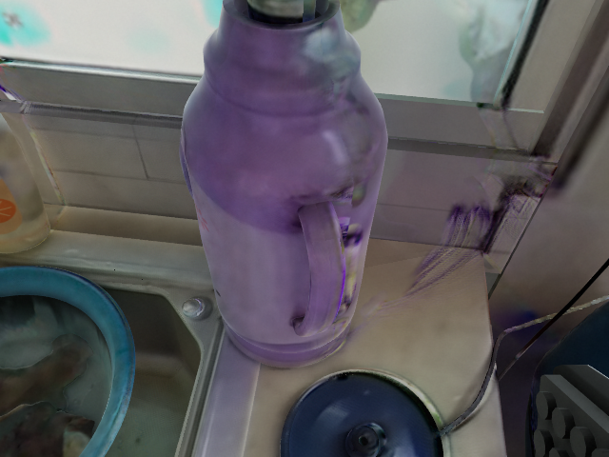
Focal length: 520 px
point [380, 117] left or right of hand: right
point [238, 208] left/right of gripper: left
Image up/down needed from the tool axis for the purple thermos flask at [275, 110]: up
measured fingertip distance to point [276, 164] (centimetres): 27.7
